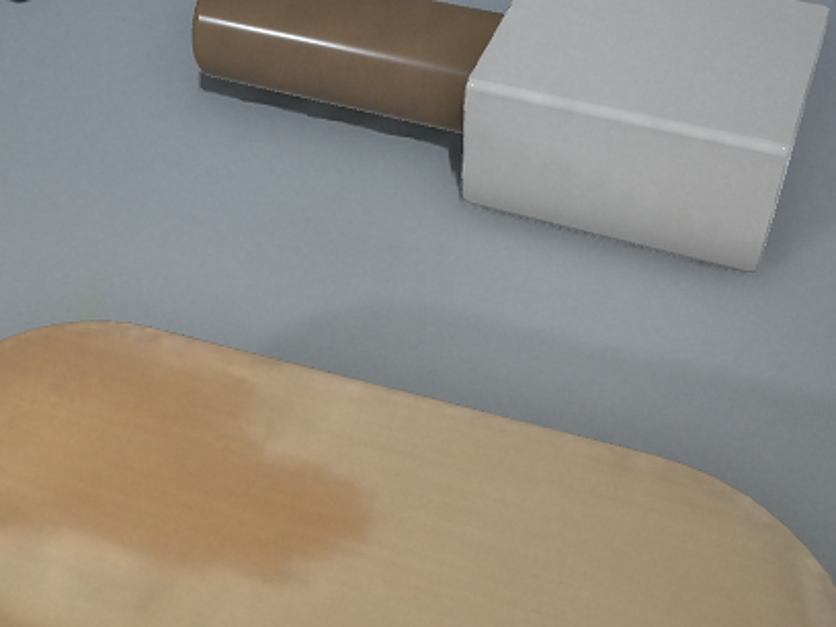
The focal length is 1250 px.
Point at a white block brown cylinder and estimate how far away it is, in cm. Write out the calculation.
Pixel: (664, 121)
Edges: (477, 62), (794, 141)
Apparent span = sqrt((794 - 477)**2 + (141 - 62)**2) = 327 px
Real span ~ 3.8 cm
Distance from the camera = focal length * real span / apparent span = 1250 * 3.8 / 327 = 14.5 cm
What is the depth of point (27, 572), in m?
0.106
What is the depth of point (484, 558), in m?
0.103
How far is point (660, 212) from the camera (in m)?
0.152
